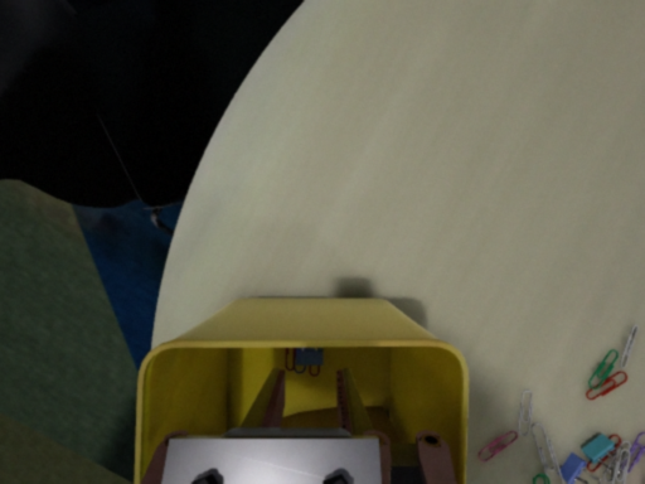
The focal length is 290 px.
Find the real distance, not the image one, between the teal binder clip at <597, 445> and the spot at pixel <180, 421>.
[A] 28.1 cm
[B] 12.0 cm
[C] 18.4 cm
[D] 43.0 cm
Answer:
A
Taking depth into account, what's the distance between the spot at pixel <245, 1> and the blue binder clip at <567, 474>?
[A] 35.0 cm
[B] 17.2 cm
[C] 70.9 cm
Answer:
C
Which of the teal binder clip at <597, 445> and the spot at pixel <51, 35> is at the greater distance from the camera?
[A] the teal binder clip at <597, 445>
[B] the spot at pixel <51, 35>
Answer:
B
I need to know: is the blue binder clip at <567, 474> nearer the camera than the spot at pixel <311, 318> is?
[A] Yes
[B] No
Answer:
B
